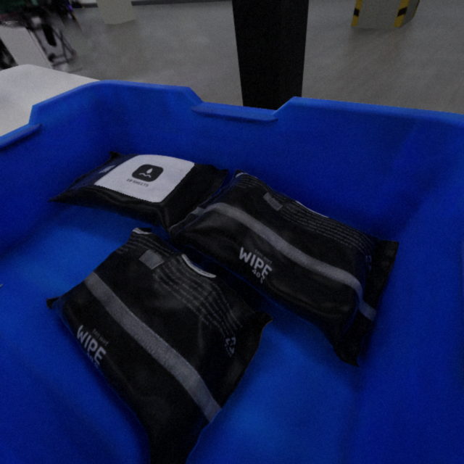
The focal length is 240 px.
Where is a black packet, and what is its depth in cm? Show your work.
Position in the image: (262, 251)
Edges: (186, 216), (377, 304)
Span in pixels = √((377 - 186)² + (304 - 216)²) = 210 px
True span ≈ 12.7 cm
Depth = focal length × true span / span in pixels = 240 × 12.7 / 210 = 14.5 cm
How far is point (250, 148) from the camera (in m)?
0.190
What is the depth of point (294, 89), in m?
0.777
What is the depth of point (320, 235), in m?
0.140
